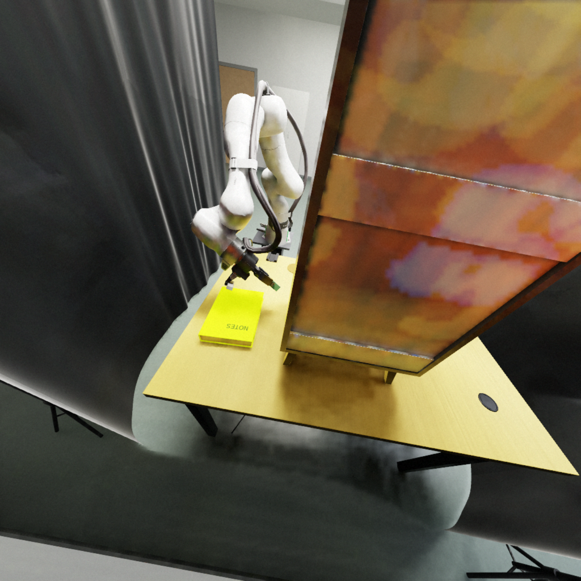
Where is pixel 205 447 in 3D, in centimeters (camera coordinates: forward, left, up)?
(100.2, 45.7, -84.0)

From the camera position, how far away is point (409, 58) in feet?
0.57

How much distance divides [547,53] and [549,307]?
1314mm

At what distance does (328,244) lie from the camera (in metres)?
0.30

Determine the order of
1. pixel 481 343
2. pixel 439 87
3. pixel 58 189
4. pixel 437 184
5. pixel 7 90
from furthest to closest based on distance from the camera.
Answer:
pixel 481 343 → pixel 58 189 → pixel 7 90 → pixel 437 184 → pixel 439 87

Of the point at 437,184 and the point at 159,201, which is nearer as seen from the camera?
the point at 437,184

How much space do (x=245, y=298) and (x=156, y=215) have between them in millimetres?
836

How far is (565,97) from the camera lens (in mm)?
177

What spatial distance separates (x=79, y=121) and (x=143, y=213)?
39.5 cm

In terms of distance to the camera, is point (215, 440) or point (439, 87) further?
point (215, 440)

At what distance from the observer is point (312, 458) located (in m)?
1.03

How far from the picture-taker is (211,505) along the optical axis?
861 millimetres

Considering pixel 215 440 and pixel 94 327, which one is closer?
pixel 94 327

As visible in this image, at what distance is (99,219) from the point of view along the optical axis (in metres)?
0.82

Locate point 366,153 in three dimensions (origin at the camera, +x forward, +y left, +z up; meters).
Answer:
(0.221, -0.090, 0.162)

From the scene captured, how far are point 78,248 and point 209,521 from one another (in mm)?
1294

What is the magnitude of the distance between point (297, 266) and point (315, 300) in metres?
0.10

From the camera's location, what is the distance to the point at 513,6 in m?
0.15

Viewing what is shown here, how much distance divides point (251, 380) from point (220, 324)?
0.21 metres

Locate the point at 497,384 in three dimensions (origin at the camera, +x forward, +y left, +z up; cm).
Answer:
(67.1, -74.4, -33.9)

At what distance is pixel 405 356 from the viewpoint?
0.47 metres

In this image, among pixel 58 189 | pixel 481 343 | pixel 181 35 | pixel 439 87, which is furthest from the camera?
pixel 181 35

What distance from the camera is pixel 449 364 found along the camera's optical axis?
706 mm
